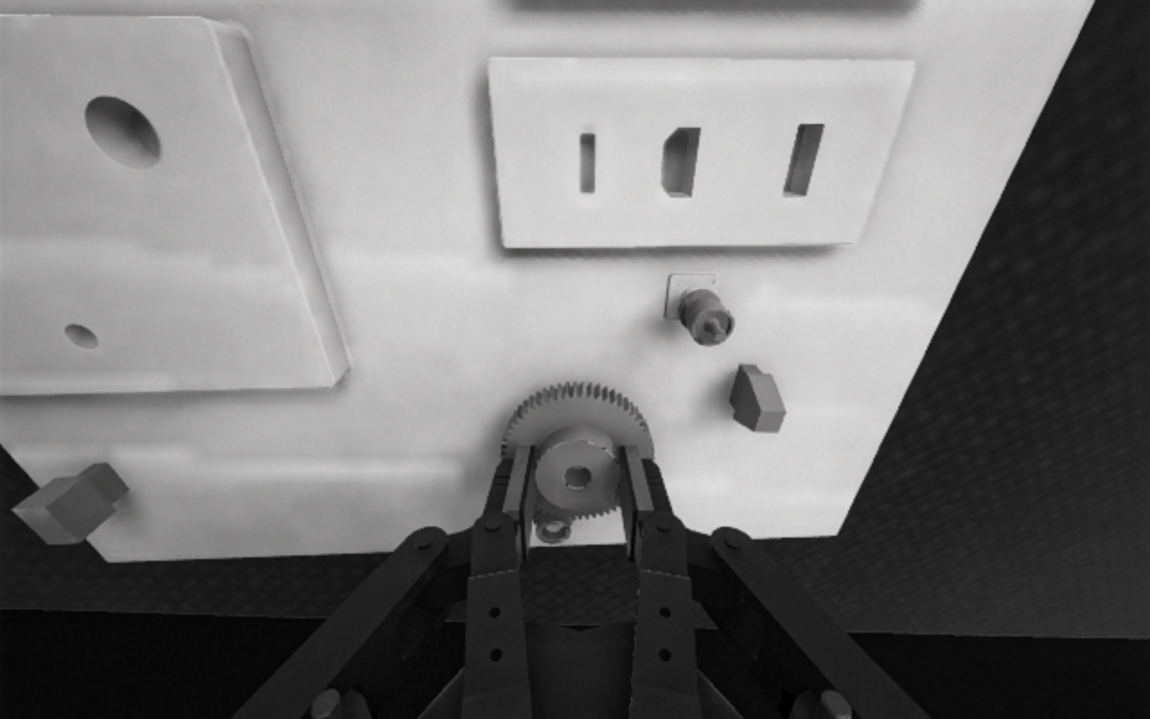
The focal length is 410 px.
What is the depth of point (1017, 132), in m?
0.13
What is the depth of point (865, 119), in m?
0.12
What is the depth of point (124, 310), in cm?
13.1
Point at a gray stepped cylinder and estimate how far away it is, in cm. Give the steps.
Location: (705, 320)
Edges: (688, 331), (723, 304)
Span in the image = sqrt((723 - 688)^2 + (331 - 304)^2) = 44 px
Real span: about 1.3 cm
Distance from the camera = focal length * real span / span in the image = 410 * 1.3 / 44 = 12.1 cm
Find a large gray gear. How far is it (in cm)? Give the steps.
Location: (595, 428)
Edges: (535, 479), (637, 410)
Span in the image = sqrt((637 - 535)^2 + (479 - 410)^2) = 123 px
Real span: about 4.7 cm
Distance from the camera = focal length * real span / span in the image = 410 * 4.7 / 123 = 15.7 cm
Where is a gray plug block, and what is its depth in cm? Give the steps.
Location: (79, 516)
Edges: (55, 478), (93, 531)
Span in the image = sqrt((93 - 55)^2 + (531 - 478)^2) = 65 px
Real span: about 2.6 cm
Distance from the camera = focal length * real span / span in the image = 410 * 2.6 / 65 = 16.4 cm
